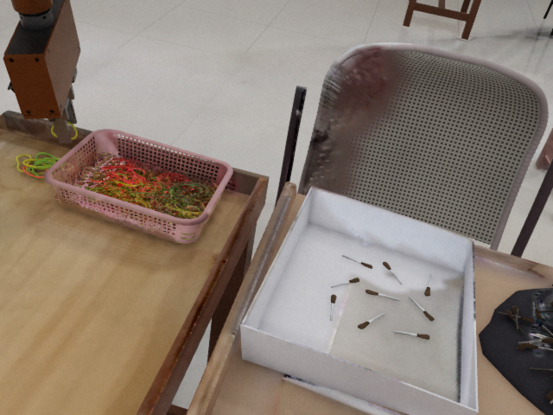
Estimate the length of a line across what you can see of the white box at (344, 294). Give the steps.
True size ≈ 25.2 cm
Edge pixels: (268, 269), (476, 338)
Size in pixels = √((476 − 268)² + (338 − 269)²) = 219 px
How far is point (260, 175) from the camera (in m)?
0.875
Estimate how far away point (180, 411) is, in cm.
123.7
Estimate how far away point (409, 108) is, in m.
1.090
